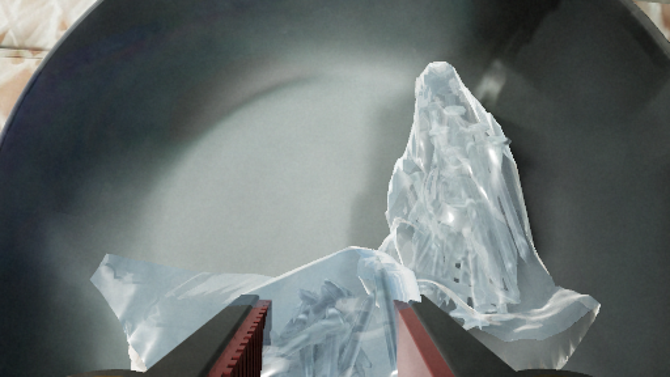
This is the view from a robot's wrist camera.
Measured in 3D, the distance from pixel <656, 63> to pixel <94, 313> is 18.5 cm.
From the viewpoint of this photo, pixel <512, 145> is 20.3 cm away.
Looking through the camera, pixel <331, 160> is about 21.9 cm away.
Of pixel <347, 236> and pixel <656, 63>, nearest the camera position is pixel <656, 63>.
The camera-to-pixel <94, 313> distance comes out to 20.7 cm.
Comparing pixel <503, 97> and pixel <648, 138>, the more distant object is pixel <503, 97>.
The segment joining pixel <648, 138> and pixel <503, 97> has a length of 5.5 cm.
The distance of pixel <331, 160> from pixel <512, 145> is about 6.3 cm.
